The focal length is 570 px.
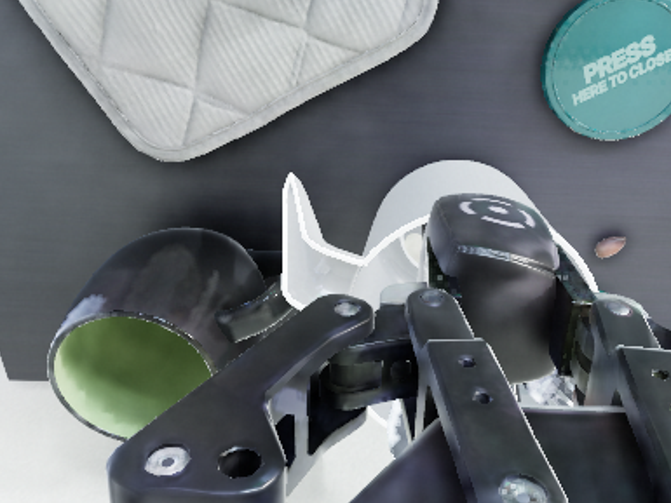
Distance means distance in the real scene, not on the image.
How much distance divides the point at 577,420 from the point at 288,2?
0.892 ft

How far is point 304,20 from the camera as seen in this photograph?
307 millimetres

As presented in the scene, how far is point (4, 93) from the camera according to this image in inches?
14.55

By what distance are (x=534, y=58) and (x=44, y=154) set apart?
12.15 inches

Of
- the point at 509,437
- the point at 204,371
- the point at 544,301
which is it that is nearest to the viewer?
the point at 509,437

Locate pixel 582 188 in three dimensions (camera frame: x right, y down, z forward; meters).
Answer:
(0.159, -0.040, 0.349)

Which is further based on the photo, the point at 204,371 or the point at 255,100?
the point at 204,371

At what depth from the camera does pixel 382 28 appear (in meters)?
0.31

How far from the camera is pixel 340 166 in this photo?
1.192ft

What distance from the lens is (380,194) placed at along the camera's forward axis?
36.9 cm

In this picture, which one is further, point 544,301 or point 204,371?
point 204,371

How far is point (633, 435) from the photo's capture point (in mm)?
89

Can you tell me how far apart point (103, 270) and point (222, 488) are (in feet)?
0.91

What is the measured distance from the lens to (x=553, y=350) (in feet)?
0.47

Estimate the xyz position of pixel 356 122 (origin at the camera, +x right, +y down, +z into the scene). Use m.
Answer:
(0.014, -0.080, 0.349)

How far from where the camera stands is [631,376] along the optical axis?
0.09 m

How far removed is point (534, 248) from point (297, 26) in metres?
0.22

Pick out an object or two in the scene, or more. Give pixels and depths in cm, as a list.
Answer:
- green round lid [602, 56]: 30.4 cm
